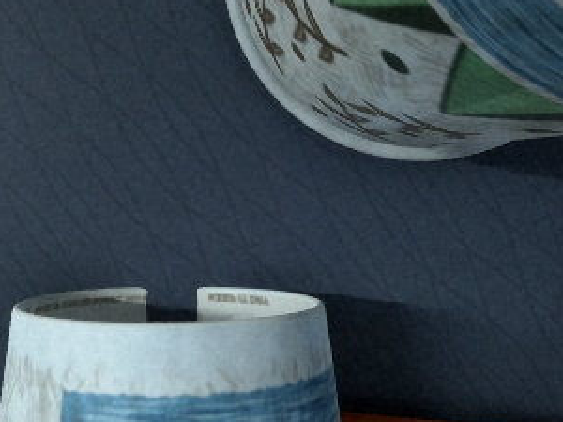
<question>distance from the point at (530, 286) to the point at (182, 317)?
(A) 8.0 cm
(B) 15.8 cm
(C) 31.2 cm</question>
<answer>(A) 8.0 cm</answer>
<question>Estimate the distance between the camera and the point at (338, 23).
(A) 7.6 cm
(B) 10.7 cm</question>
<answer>(B) 10.7 cm</answer>
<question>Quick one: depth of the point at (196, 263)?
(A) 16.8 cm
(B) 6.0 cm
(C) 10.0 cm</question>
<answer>(A) 16.8 cm</answer>
